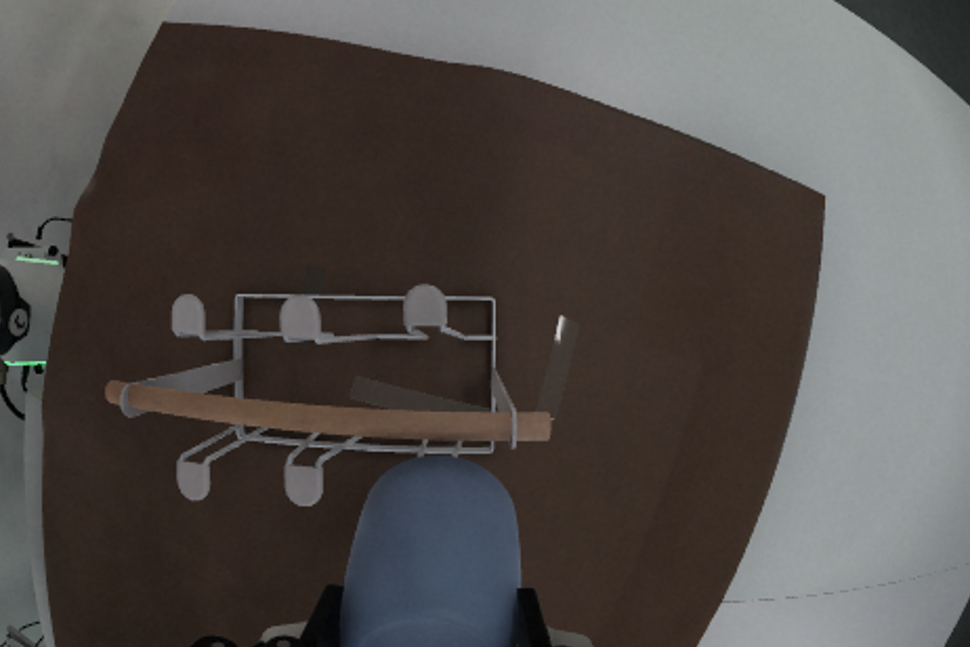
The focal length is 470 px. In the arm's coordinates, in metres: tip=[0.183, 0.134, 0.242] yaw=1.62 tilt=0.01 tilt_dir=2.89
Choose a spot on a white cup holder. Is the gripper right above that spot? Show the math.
White cup holder: pixel (303, 324)
Where the gripper would land: (446, 437)
Offset right in the image: about -0.072 m
Offset up in the image: about 0.101 m
Image right, in the arm's axes = (cos(yaw), sin(yaw)) = (cos(1.62), sin(1.62)) = (-0.049, 0.999)
Image up, in the arm's axes = (-sin(yaw), cos(yaw)) = (-0.999, -0.049)
Move = offset right * image right + offset up * image up = -0.072 * (-0.049, 0.999) + 0.101 * (-0.999, -0.049) = (-0.097, -0.077) m
Goal = tip + move = (0.183, 0.134) + (-0.097, -0.077) = (0.086, 0.057) m
Distance to move = sqrt((-0.097)^2 + (-0.077)^2) = 0.124 m
Lined up (within 0.02 m)? 0.124 >= 0.02, so no
